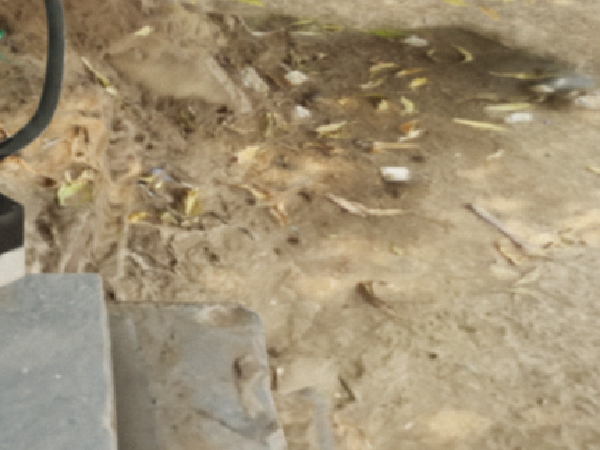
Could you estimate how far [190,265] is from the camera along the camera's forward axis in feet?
3.704

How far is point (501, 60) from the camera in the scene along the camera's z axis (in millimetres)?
1766

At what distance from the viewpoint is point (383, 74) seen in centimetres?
166.9

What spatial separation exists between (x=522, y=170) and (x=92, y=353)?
2.417ft

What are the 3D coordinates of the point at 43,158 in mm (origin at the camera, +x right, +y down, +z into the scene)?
(-246, -64, 1158)

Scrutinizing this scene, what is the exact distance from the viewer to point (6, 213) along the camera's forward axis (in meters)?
0.638

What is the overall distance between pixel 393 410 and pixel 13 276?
38.8 centimetres

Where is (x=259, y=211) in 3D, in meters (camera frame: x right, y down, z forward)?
(-0.042, -0.014, 1.242)

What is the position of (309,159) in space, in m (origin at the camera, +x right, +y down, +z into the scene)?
(0.011, -0.075, 1.389)

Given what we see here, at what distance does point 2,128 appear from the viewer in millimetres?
1160

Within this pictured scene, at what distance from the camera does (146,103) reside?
1408 millimetres

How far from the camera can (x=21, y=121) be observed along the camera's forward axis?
1200 millimetres

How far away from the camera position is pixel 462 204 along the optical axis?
4.300ft

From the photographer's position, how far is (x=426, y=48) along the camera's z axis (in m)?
1.797
